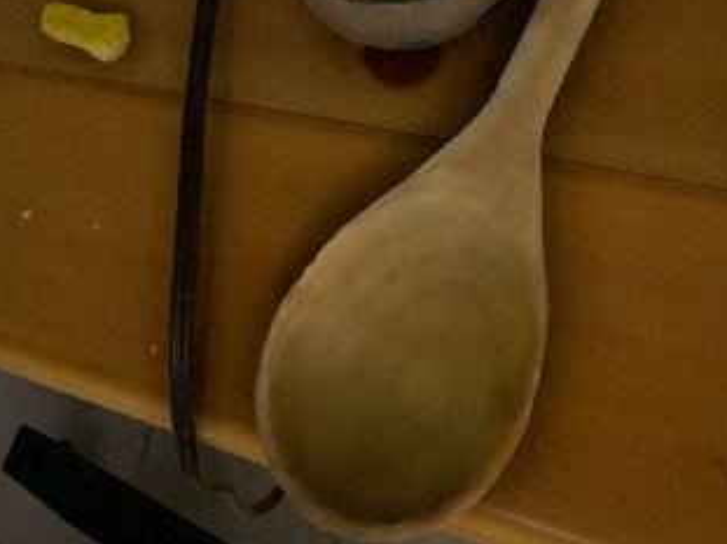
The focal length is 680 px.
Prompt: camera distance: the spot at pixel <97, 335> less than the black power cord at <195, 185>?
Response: No.

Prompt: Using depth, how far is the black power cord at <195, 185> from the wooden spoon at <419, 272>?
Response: 0.054 m.

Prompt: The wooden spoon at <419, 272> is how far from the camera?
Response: 0.158 m.

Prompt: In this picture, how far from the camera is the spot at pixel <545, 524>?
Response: 0.163 m.

